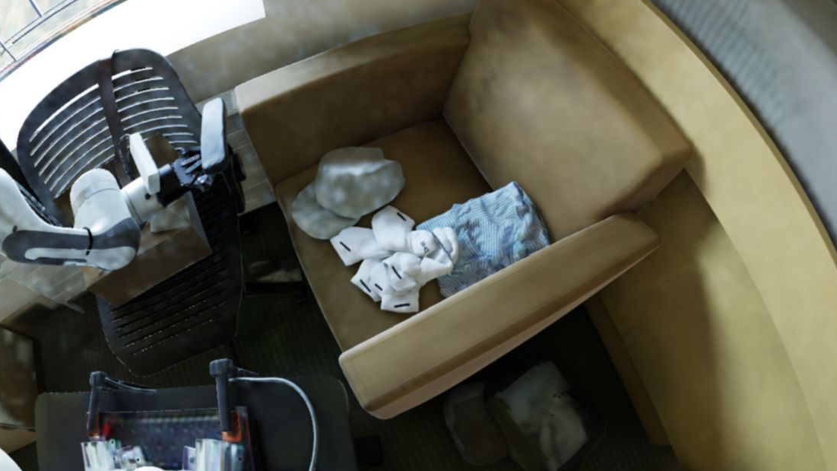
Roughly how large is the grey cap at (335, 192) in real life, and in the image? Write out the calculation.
True size ≈ 25.6 cm
Edges: (294, 219), (386, 159)
Apparent size = √((386 − 294)² + (219 − 159)²) = 110 px
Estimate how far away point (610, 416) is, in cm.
130.8
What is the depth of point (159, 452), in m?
0.424
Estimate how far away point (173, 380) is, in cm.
112.3
